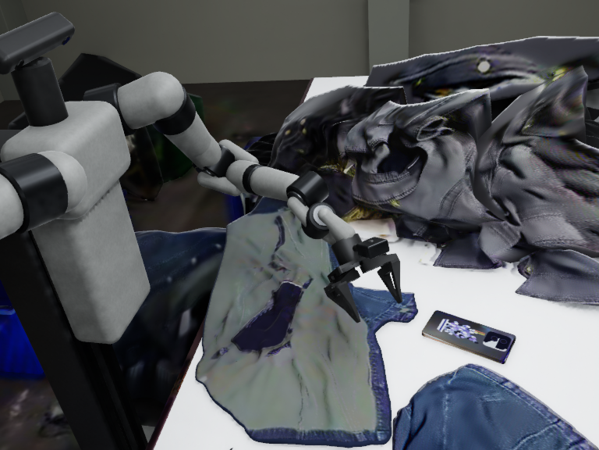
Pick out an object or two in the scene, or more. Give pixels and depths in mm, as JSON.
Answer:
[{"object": "black phone", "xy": [454, 333], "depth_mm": 1097}]

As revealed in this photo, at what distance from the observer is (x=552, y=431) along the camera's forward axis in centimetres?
90.8

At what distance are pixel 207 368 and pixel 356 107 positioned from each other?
0.82 metres

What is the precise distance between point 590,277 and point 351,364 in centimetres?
52.5

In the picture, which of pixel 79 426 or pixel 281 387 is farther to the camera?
pixel 79 426

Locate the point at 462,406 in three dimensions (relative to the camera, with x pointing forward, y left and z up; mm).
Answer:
(943, -271, -302)

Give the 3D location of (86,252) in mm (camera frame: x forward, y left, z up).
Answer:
(921, 351, -46)

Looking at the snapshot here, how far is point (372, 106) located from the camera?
1.53 m

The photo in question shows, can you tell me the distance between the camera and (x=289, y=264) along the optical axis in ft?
4.25

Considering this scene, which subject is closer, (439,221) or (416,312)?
(416,312)

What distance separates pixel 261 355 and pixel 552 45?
3.970 feet

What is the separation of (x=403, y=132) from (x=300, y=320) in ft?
1.59

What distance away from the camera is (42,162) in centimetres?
68.9

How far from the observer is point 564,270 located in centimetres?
117.9

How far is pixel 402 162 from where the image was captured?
131.6cm

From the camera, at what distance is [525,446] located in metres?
0.88

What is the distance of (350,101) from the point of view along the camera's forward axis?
156.3 cm

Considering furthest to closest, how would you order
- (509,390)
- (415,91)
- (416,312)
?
1. (415,91)
2. (416,312)
3. (509,390)
